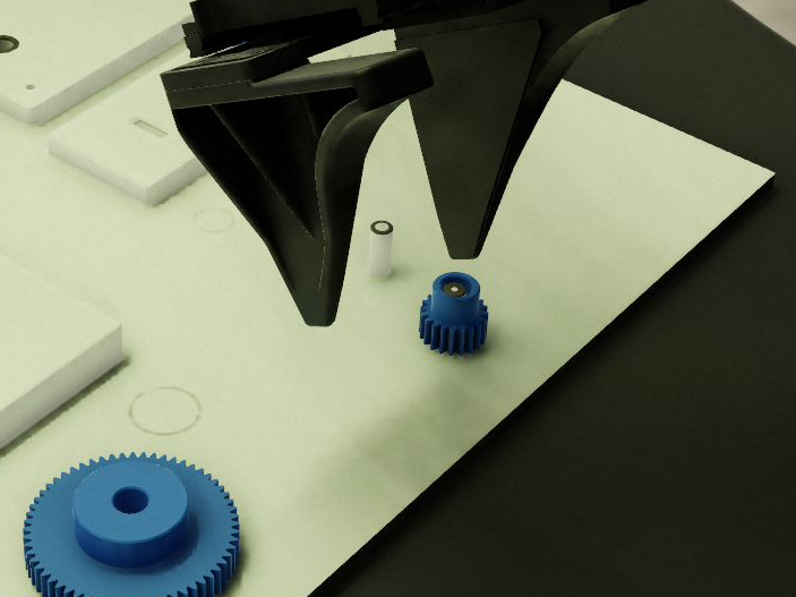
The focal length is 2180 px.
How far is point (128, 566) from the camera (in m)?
0.618
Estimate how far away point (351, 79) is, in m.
0.536
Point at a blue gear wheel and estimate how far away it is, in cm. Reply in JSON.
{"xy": [133, 512], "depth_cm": 63.5}
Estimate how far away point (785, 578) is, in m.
0.651
